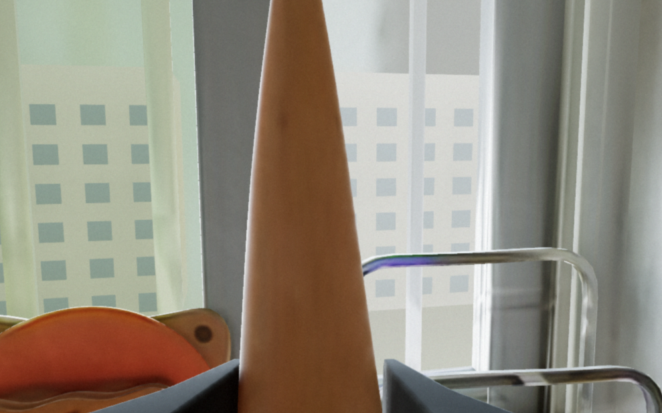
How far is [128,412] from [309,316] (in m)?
0.036

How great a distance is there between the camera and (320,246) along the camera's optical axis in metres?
0.098

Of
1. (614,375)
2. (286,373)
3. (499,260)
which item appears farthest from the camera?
(499,260)

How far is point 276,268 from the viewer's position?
0.097 m

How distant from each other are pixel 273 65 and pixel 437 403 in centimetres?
6.8

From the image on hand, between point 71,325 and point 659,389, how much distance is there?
0.408 m

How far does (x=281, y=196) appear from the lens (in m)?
0.098

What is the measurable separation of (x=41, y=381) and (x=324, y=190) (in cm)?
34.9

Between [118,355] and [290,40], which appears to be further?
[118,355]

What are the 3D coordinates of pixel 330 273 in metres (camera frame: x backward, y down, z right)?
(-0.098, 0.013, 0.000)

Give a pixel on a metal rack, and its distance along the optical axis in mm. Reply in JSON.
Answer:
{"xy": [647, 385], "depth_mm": 353}

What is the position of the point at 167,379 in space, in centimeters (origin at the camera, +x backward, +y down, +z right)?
(-37.2, 12.4, -11.6)

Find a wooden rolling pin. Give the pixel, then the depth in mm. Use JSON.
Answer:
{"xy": [308, 178], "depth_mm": 99}

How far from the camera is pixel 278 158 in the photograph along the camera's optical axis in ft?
0.327

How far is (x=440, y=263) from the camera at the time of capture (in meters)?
0.388

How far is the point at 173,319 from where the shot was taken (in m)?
0.381

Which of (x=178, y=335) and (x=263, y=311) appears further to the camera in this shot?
(x=178, y=335)

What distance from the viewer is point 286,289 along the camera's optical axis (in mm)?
96

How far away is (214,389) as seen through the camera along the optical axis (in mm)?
88
